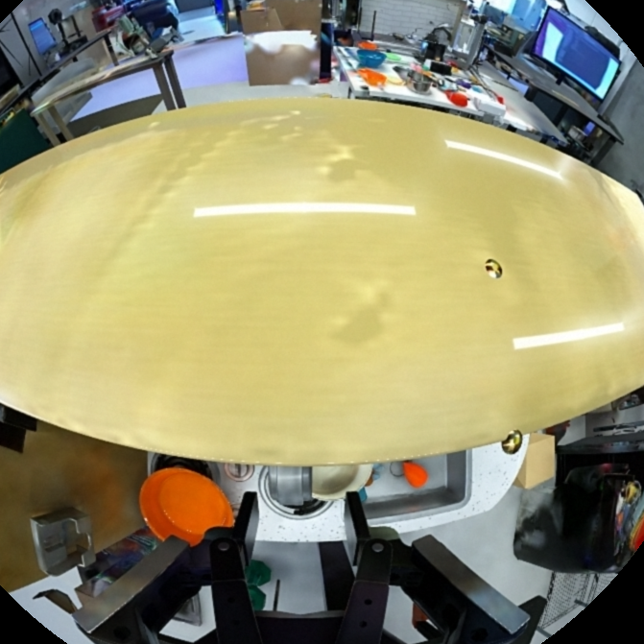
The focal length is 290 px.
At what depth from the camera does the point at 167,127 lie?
0.344 feet

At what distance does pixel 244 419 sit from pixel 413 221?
0.082 meters

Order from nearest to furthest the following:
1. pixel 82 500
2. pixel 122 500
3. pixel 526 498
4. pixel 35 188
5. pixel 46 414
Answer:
pixel 46 414 → pixel 35 188 → pixel 82 500 → pixel 122 500 → pixel 526 498

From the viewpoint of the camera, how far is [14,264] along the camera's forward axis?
0.077 meters

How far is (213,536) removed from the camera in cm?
9.1

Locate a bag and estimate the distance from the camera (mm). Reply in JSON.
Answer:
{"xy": [546, 506], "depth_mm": 725}

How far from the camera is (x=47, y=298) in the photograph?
2.90 inches

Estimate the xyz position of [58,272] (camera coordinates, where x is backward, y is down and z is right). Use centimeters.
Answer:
(-7.7, -1.8, -10.5)

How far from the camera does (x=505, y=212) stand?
0.320ft

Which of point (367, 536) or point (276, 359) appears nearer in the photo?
point (276, 359)

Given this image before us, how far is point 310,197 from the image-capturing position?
3.62 inches

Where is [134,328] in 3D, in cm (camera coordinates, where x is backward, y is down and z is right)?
(-7.3, 0.3, -5.6)

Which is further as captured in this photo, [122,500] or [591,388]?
[122,500]

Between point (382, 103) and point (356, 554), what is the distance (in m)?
0.217

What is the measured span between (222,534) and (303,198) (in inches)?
5.48

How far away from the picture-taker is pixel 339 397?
71 mm

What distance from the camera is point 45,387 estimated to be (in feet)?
0.208

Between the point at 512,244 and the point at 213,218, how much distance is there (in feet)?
0.368
